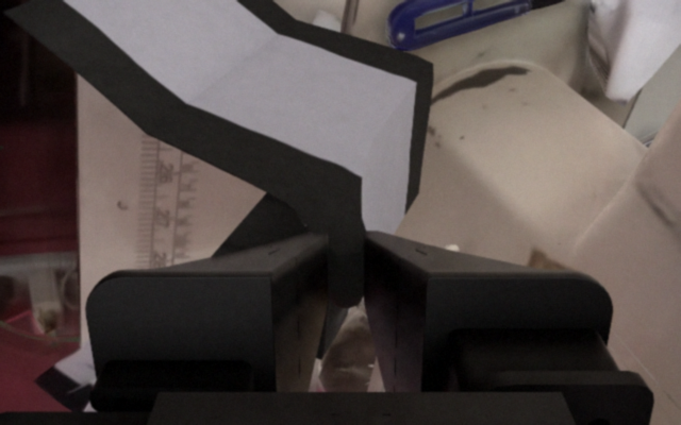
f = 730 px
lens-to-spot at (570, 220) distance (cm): 26.2
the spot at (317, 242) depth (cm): 15.5
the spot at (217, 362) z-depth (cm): 11.5
